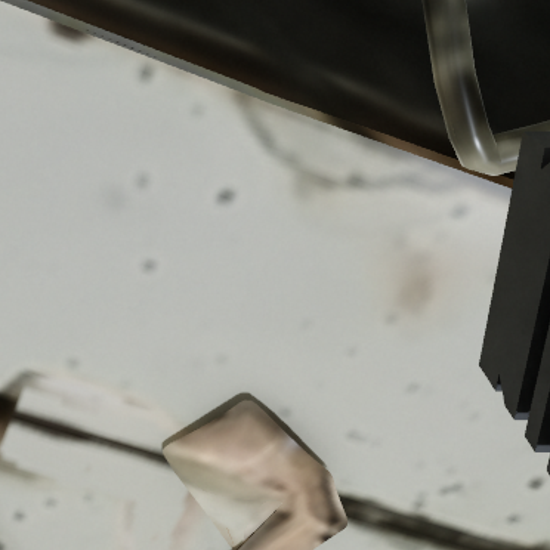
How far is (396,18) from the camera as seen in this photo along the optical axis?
0.834ft

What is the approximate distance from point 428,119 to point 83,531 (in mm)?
128

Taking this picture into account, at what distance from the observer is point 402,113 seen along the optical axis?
177 millimetres

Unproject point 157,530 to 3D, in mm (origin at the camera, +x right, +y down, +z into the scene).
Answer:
(-29, 62, 200)

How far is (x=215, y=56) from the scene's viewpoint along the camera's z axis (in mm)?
157

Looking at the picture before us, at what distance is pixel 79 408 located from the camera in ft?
0.586

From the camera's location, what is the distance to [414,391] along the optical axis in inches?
7.35

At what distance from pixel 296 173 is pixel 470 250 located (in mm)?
41

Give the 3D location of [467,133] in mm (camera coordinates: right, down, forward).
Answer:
(29, -22, 124)

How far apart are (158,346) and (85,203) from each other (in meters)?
0.037

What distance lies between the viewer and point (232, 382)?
180 mm

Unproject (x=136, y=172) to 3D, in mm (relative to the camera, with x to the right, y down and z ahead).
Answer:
(-27, -20, 151)

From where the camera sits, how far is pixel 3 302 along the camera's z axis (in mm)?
162

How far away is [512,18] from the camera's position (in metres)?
0.269

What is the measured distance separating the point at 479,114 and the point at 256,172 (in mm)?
46

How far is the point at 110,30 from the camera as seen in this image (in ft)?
0.475
